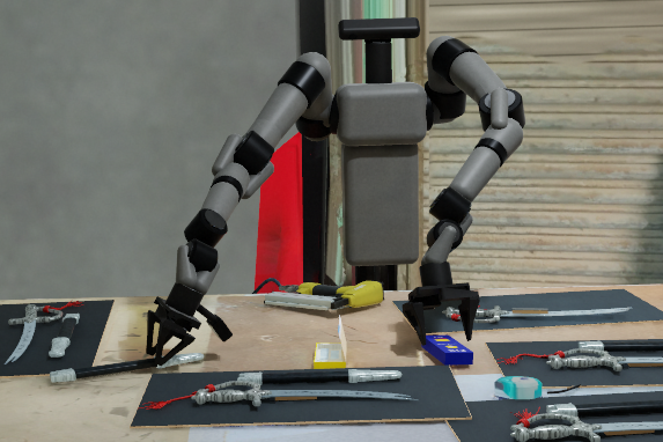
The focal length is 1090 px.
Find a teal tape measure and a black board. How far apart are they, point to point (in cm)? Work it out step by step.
Teal tape measure: at (513, 384), depth ≈ 173.6 cm
Black board: at (635, 429), depth ≈ 157.1 cm
Offset in the image plane ≈ 14.8 cm
Depth offset = 173.6 − 157.1 = 16.5 cm
Total distance = √(offset in the image plane² + depth offset²) = √(14.8² + 16.5²) = 22.2 cm
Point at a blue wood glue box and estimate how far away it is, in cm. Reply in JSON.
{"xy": [443, 353], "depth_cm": 190.6}
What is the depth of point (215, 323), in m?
1.974
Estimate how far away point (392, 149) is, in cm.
243.7
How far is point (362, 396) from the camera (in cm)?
174.1
